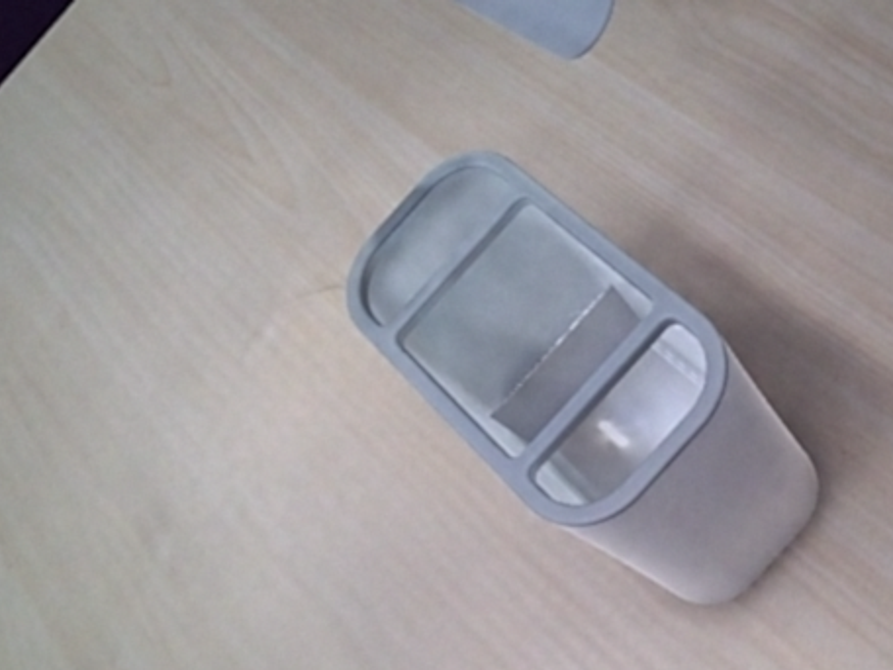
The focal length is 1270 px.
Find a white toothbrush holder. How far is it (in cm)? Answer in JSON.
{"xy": [570, 363], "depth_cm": 49.6}
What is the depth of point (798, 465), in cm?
43.9
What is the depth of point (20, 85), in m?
0.78
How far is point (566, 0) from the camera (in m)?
0.32
